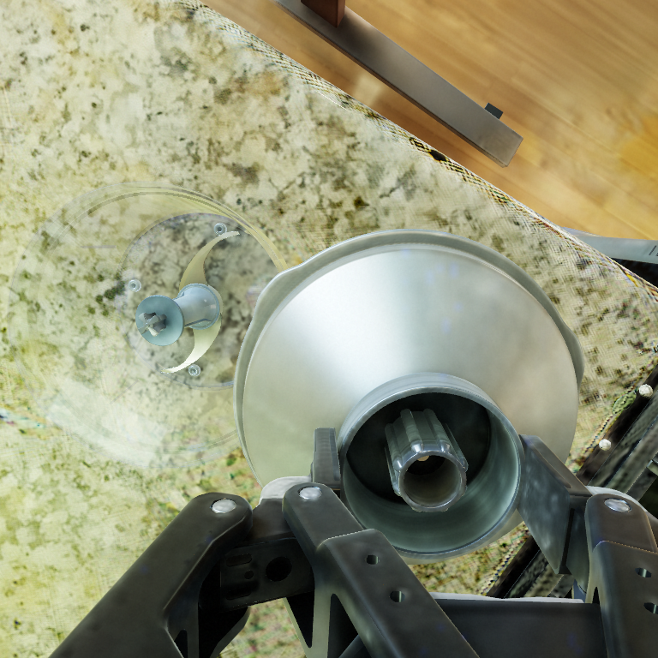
The extra depth of the spot at (x=253, y=157) over the food processor blade at (x=164, y=328) is 5.3 centimeters.
The spot at (x=578, y=610) lies at roughly 8.8 centimeters from the camera.
Comparing the spot at (x=35, y=179) and the spot at (x=457, y=431), the more distant object is the spot at (x=35, y=179).
The spot at (x=41, y=623) is at a depth of 39.8 centimeters.
The direct distance between the spot at (x=35, y=179) and the food processor blade at (x=164, y=328) works out to 14.7 centimeters.
From the viewpoint of this photo, the spot at (x=415, y=326) is 16.7 centimeters away.
